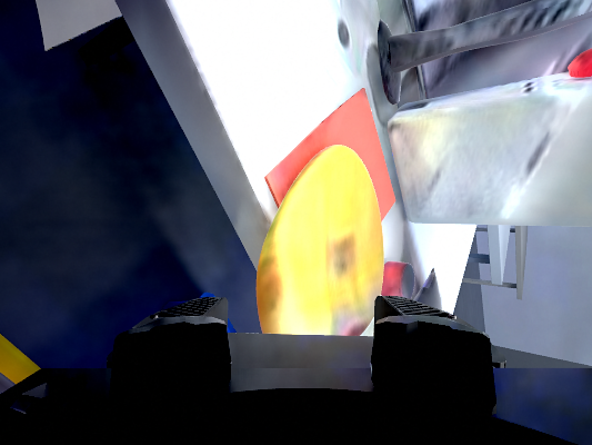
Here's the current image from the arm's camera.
**Question:** camera to pixel (333, 195) distance pls
**Answer:** 0.270 m

**Question:** I'd like to know which is nearer the camera: pixel (290, 314) or pixel (520, 151).
**Answer:** Pixel (290, 314)

**Question:** What's the distance to pixel (308, 287) from the camera position?
**Answer:** 0.245 m

**Question:** Tell me the distance from the camera to pixel (302, 215).
**Answer:** 0.231 m

**Question:** Let me know the depth of pixel (497, 218).
**Answer:** 0.396 m

**Question:** Quick one: depth of pixel (327, 198)?
**Answer:** 0.260 m

